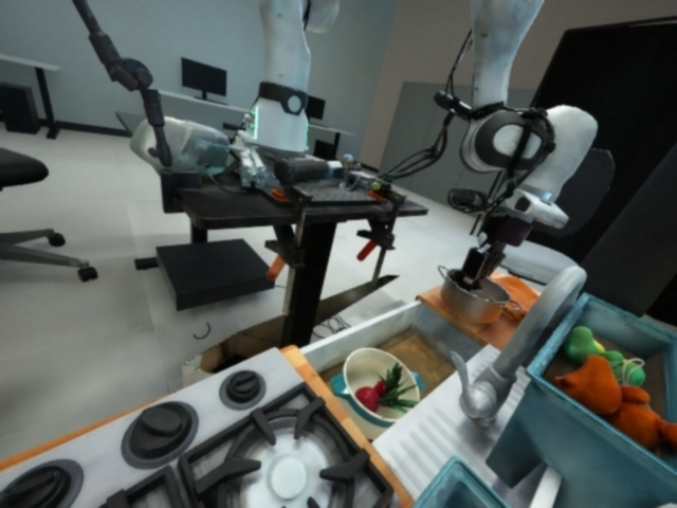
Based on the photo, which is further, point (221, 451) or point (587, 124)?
point (587, 124)

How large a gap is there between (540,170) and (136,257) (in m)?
1.76

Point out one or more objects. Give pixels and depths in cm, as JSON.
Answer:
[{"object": "gray faucet lever", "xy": [473, 398], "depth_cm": 30.8}, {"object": "gray faucet spout", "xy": [555, 297], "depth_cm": 28.2}, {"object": "radish", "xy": [373, 405], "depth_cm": 39.7}, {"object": "silver steel pot", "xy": [471, 312], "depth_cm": 53.2}, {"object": "black cylinder", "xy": [298, 174], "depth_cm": 57.1}]

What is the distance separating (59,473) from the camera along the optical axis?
0.670 ft

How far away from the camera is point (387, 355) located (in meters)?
0.47

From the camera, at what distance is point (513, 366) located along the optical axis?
1.039 ft

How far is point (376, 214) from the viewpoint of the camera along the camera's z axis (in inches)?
23.96

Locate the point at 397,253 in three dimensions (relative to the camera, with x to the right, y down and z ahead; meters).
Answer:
(0.506, -0.005, 2.311)

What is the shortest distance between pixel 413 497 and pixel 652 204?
0.44 meters

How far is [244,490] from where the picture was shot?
0.22 m

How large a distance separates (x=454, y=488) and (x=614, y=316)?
371 millimetres

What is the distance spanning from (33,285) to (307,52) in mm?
1447

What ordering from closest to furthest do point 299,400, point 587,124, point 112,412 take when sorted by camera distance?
point 299,400
point 587,124
point 112,412

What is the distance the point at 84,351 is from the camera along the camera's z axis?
92.2 cm

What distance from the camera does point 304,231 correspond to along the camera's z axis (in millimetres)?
632

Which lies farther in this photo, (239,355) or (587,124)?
(239,355)

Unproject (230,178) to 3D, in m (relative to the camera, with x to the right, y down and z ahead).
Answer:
(-0.237, -0.165, 0.586)

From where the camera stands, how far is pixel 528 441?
8.69 inches
